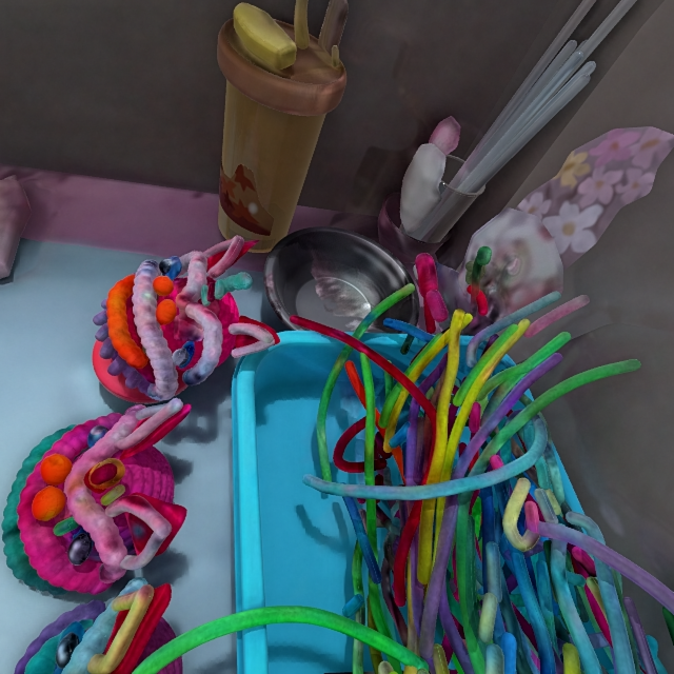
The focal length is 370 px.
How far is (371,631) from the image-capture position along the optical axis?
18.0cm

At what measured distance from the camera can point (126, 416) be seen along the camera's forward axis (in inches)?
8.81

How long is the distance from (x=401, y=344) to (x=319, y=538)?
0.15m

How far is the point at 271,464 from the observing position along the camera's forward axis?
0.892 ft

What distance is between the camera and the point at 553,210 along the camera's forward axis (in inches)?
11.19

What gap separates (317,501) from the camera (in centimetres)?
26.8

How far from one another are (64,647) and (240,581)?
0.265 ft

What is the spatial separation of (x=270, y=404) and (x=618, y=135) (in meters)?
0.30

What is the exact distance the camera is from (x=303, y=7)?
0.780 feet

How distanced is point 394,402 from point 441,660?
0.13 m

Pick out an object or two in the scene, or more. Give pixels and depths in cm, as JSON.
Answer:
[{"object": "arched lilac pipe cleaner", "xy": [590, 544], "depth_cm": 18.4}, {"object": "arched light blue pipe cleaner", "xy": [418, 490], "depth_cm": 19.7}, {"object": "green pipe cleaner", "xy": [146, 667], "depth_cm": 14.4}, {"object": "pink lion head ornament", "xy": [110, 521], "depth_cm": 19.3}, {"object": "long red pipe cleaner", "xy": [395, 371], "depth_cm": 25.2}]

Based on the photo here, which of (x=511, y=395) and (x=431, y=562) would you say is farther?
(x=511, y=395)

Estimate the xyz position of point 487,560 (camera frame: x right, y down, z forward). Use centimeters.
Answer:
(7.6, 11.4, 19.1)

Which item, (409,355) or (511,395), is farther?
(409,355)

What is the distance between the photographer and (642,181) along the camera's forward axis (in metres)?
0.23

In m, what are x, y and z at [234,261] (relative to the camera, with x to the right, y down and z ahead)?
(-0.066, -0.048, 0.241)

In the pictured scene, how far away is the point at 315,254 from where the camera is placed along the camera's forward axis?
0.37 m

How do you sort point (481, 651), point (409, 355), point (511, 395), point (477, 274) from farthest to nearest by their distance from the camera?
point (409, 355) > point (477, 274) > point (511, 395) > point (481, 651)
